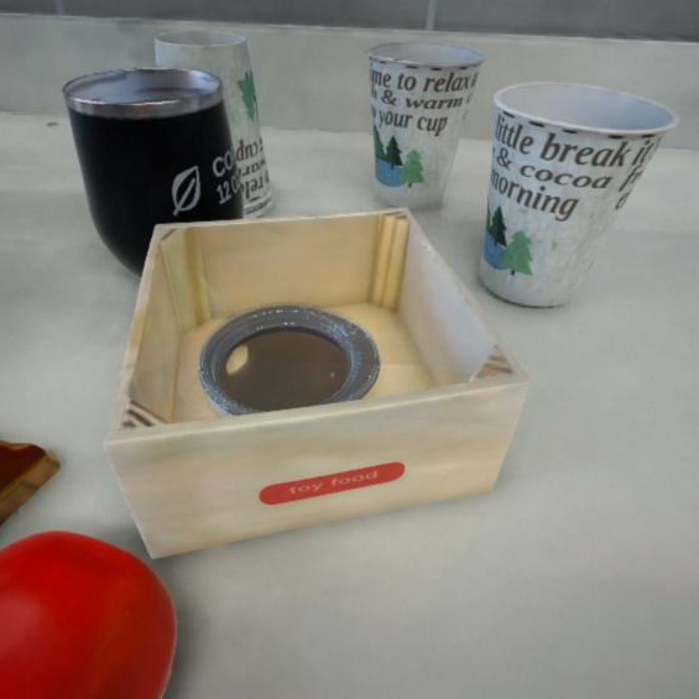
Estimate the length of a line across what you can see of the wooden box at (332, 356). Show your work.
Physical size: about 13.3 cm
Edges: (112, 400), (493, 324)
Size in the image = sqrt((493 - 112)^2 + (400 - 324)^2) = 389 px
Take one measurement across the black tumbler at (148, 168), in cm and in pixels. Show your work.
Physical size: about 8.1 cm
Edges: (84, 183), (233, 149)
Size in the image = sqrt((233 - 84)^2 + (183 - 149)^2) = 153 px
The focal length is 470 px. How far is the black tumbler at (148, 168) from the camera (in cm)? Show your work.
Depth = focal length * physical size / size in the image = 470 * 8.1 / 153 = 24.9 cm
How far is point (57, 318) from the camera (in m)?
0.272
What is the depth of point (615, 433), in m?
0.218
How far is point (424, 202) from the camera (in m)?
0.396
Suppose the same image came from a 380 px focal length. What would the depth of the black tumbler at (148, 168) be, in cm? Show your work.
Depth = focal length * physical size / size in the image = 380 * 8.1 / 153 = 20.1 cm
